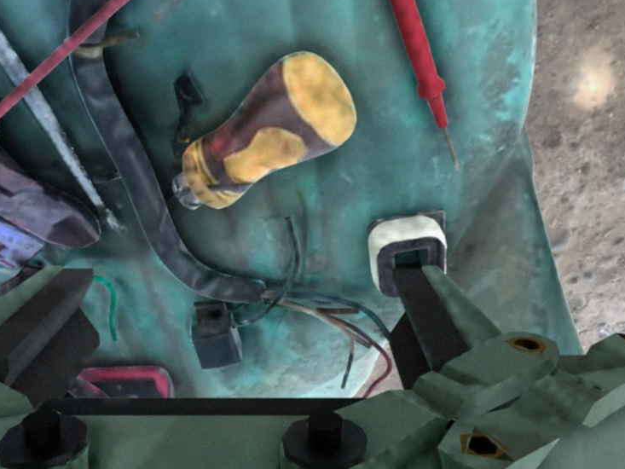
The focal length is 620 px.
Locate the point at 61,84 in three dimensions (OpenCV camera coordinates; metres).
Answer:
(-0.088, -0.052, 0.216)

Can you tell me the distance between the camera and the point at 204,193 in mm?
221

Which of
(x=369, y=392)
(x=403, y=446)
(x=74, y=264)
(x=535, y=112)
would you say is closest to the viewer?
(x=403, y=446)

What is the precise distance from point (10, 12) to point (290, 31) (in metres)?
0.091

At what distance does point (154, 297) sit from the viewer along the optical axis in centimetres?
28.2

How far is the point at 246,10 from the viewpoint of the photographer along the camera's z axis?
0.207 metres

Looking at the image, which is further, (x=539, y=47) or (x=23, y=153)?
(x=539, y=47)

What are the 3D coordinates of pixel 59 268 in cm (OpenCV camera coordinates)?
(-6.5, 0.9, 15.7)

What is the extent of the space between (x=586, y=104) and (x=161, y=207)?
654 mm

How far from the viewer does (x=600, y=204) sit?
2.770 feet

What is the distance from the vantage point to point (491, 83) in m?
0.234

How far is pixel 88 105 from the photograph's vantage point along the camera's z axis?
21.3cm

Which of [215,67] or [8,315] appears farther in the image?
[215,67]

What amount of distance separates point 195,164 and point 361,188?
73 millimetres

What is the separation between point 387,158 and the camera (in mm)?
249

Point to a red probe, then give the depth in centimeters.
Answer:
(406,13), 20.5 centimeters

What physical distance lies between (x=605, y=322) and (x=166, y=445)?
104.4cm

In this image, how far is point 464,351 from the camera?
11.5 cm
